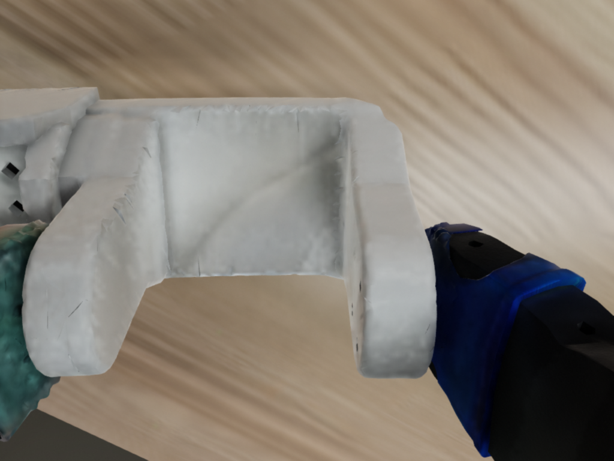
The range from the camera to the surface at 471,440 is 0.25 m.
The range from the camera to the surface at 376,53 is 0.18 m.
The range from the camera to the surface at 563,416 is 0.08 m.
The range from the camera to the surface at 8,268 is 0.09 m.
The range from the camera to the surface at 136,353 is 0.23 m.
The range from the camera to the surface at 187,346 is 0.23 m.
